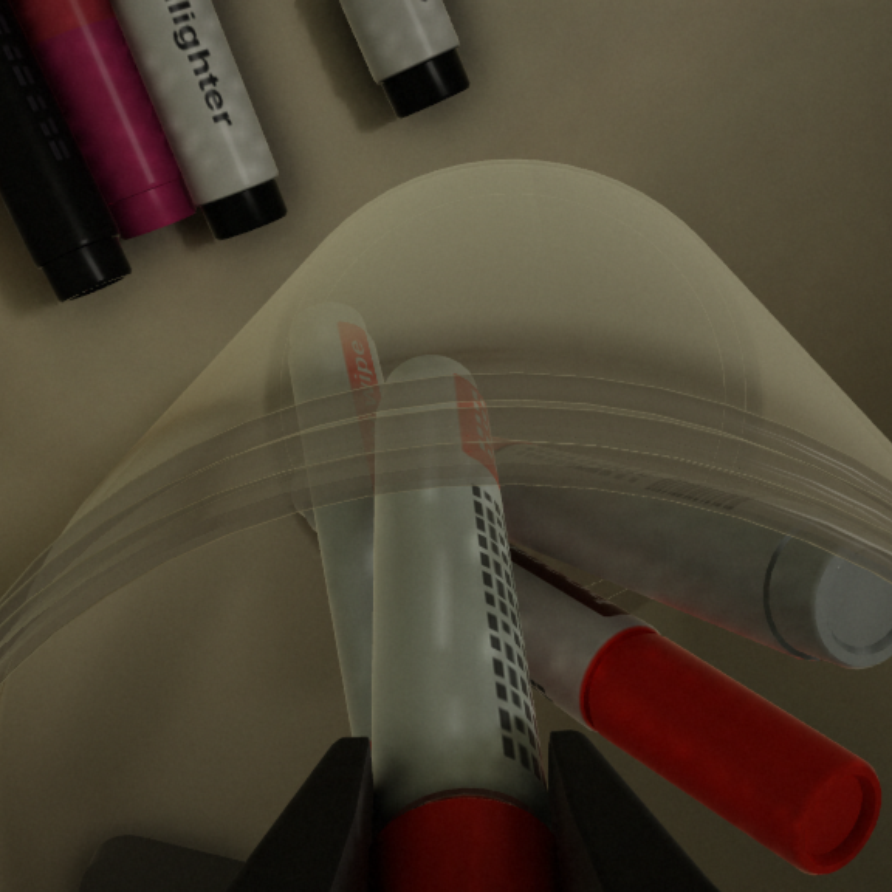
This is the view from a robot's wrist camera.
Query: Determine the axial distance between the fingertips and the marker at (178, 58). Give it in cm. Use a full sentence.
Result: The fingertips would come level with the marker at (178, 58) after a forward move of 13.4 centimeters.
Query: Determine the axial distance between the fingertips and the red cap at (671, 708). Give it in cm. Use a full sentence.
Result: The fingertips would come level with the red cap at (671, 708) after a forward move of 3.7 centimeters.
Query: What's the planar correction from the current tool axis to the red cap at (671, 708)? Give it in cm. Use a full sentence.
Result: The sideways and vertical offset from the gripper's axis to the red cap at (671, 708) is 2.8 centimeters right and 2.1 centimeters down.
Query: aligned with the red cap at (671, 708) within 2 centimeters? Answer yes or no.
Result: No
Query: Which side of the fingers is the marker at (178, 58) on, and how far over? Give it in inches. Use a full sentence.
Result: Laterally, the marker at (178, 58) lies away from the gripper tips by 1.8 inches left.
